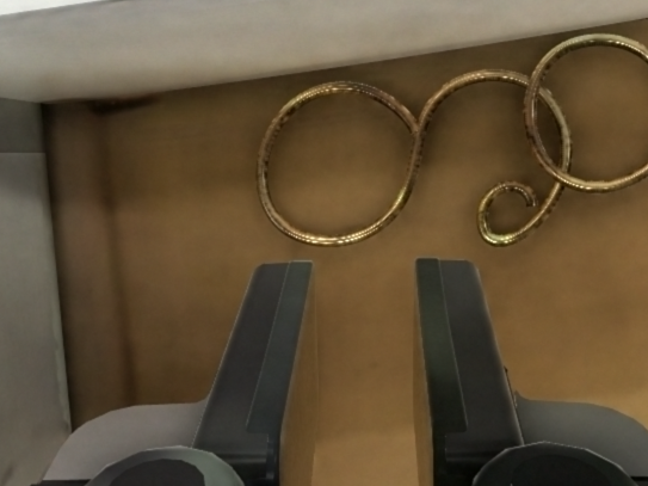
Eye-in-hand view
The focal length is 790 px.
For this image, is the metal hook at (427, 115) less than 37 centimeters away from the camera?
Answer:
yes
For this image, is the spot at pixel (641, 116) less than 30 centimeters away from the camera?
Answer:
yes
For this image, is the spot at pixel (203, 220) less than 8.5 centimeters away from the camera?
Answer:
no
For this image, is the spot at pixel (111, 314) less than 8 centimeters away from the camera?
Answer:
no
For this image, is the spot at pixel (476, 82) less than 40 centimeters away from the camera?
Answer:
yes
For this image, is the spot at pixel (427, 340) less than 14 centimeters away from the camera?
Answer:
yes
